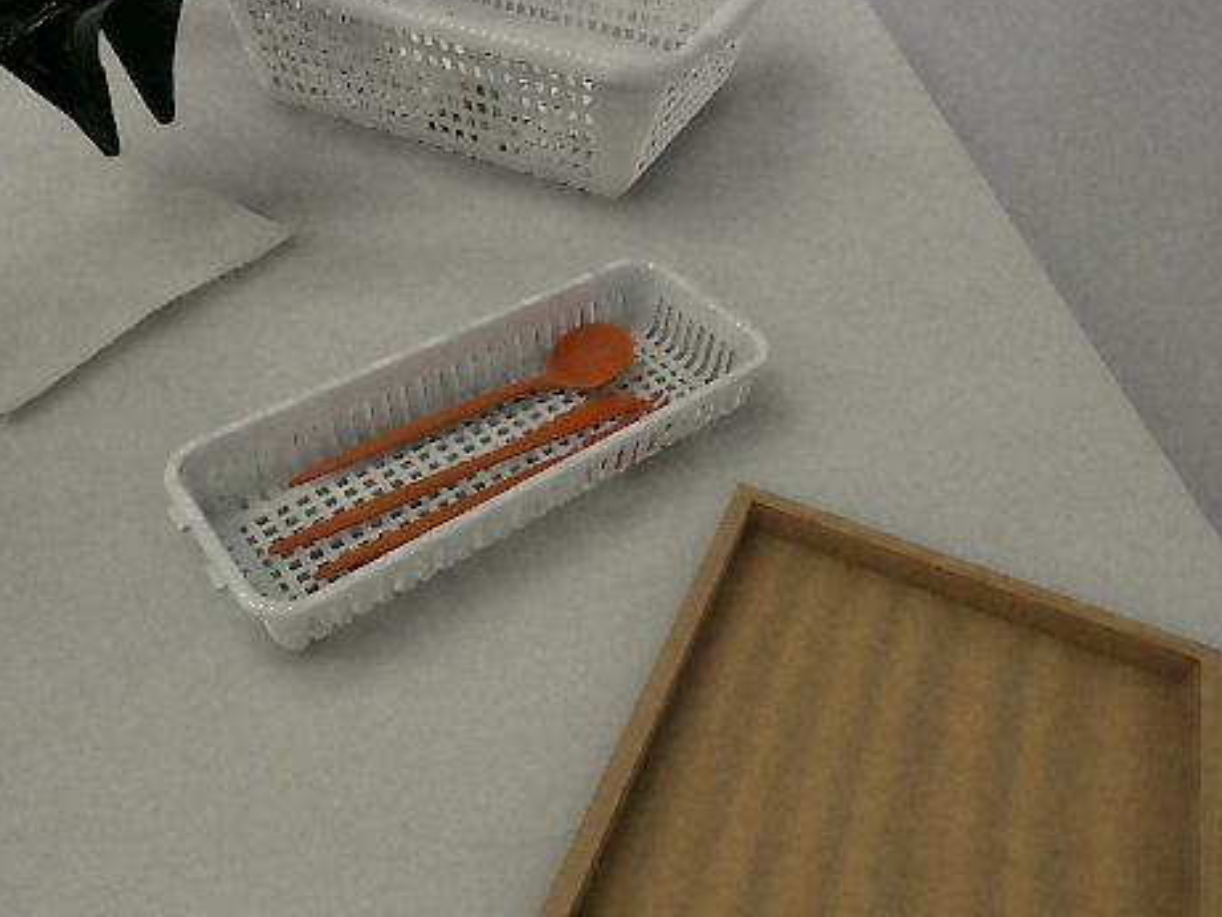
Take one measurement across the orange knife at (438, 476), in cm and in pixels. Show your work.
Actual size ≈ 18.5 cm
Edge pixels: (267, 547), (630, 397)
Size in pixels = √((630 - 267)² + (547 - 397)²) = 393 px
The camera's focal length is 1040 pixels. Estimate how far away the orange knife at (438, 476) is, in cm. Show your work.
Depth = focal length · actual size / size in pixels = 1040 · 18.5 / 393 = 49.0 cm
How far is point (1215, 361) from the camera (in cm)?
47.2
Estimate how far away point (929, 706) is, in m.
0.389
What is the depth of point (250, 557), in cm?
43.4
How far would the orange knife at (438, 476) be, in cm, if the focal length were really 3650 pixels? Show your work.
Depth = focal length · actual size / size in pixels = 3650 · 18.5 / 393 = 171.8 cm
